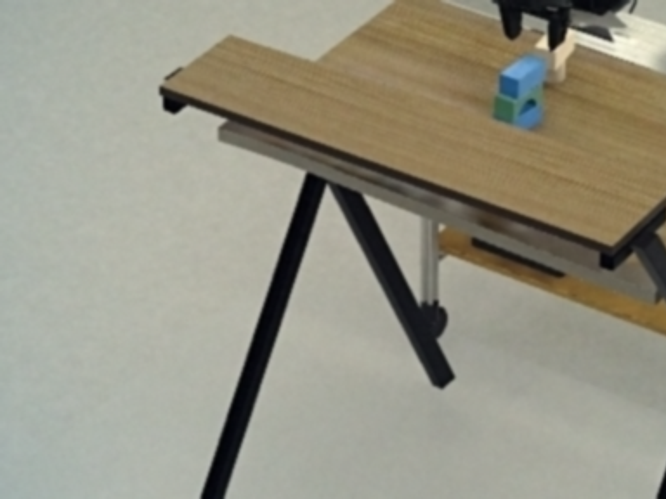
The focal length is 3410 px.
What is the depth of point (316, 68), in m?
4.148
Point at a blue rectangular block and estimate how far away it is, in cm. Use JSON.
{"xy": [512, 77], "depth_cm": 421.6}
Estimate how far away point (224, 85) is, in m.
4.113
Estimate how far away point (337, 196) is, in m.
4.604
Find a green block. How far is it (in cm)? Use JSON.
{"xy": [510, 104], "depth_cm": 422.8}
